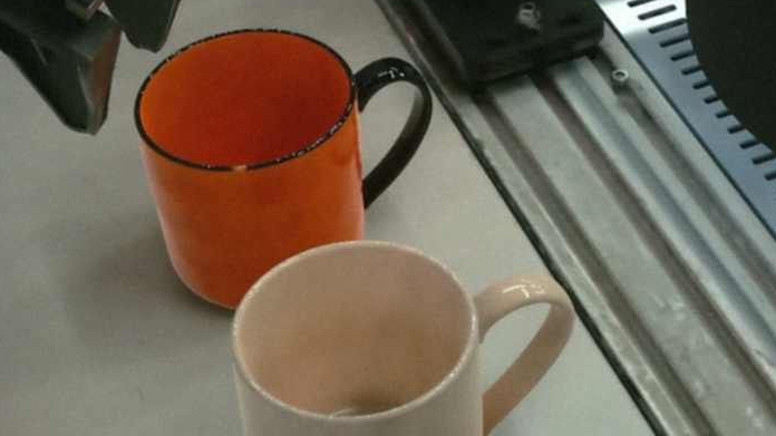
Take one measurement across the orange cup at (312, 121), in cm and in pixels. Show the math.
Actual span ≈ 12.0 cm
Endpoints: (156, 207), (413, 67)
Apparent span = sqrt((413 - 156)^2 + (207 - 67)^2) = 293 px
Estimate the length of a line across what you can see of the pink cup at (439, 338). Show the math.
Actual span ≈ 12.9 cm
Endpoints: (229, 338), (569, 338)
Apparent span = 569 - 229 = 340 px
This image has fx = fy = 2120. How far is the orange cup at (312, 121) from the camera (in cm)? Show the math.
Distance = focal length * actual span / apparent span = 2120 * 12.0 / 293 = 86.8 cm
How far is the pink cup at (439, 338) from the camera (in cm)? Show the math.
Distance = focal length * actual span / apparent span = 2120 * 12.9 / 340 = 80.4 cm
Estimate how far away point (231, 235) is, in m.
0.846
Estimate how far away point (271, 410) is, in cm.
73.2
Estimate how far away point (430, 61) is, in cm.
99.3
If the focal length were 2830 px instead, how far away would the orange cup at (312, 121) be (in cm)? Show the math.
Distance = focal length * actual span / apparent span = 2830 * 12.0 / 293 = 115.9 cm
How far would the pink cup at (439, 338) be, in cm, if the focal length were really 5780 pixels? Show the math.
Distance = focal length * actual span / apparent span = 5780 * 12.9 / 340 = 219.3 cm
